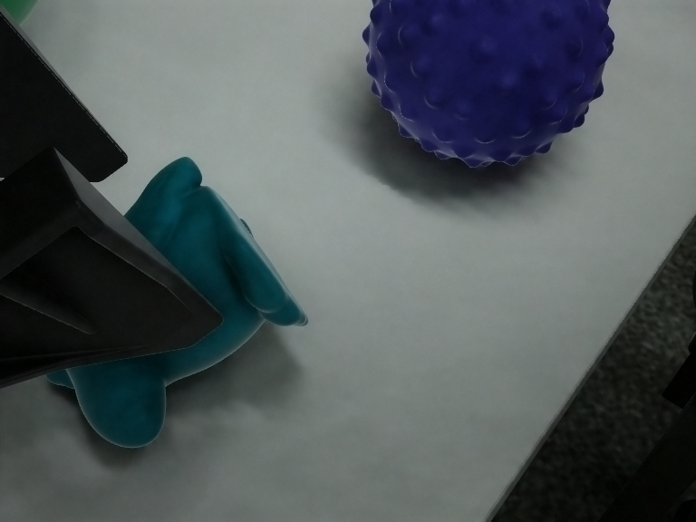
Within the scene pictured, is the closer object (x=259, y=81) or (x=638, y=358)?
(x=259, y=81)

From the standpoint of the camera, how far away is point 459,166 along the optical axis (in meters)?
0.366

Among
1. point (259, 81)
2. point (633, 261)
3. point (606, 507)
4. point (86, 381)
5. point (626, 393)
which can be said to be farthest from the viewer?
point (626, 393)

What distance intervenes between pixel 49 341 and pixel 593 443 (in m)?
0.868

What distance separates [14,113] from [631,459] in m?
0.859

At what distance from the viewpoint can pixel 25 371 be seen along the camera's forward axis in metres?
0.229

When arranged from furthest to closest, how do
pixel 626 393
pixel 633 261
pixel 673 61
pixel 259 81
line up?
1. pixel 626 393
2. pixel 673 61
3. pixel 259 81
4. pixel 633 261

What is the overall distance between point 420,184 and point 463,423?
0.096 m

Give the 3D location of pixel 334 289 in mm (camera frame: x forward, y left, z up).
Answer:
(328, 4, -9)

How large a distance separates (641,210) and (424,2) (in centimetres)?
11.5

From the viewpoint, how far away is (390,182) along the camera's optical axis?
1.175 ft

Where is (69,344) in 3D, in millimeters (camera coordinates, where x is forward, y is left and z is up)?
(237, 66, -20)

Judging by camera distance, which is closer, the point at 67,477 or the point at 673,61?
the point at 67,477

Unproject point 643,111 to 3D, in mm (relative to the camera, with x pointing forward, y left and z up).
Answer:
(394, -116, 59)

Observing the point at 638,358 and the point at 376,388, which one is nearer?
the point at 376,388

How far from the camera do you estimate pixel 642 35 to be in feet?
1.384

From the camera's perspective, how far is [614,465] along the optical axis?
1010 mm

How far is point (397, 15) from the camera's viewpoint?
0.320 meters

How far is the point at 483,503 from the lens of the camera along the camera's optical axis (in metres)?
0.288

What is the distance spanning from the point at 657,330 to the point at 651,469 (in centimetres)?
81.2

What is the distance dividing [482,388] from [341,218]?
0.078m

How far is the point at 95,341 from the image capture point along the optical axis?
24.1 cm

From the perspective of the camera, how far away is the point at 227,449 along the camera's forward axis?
29.0 centimetres
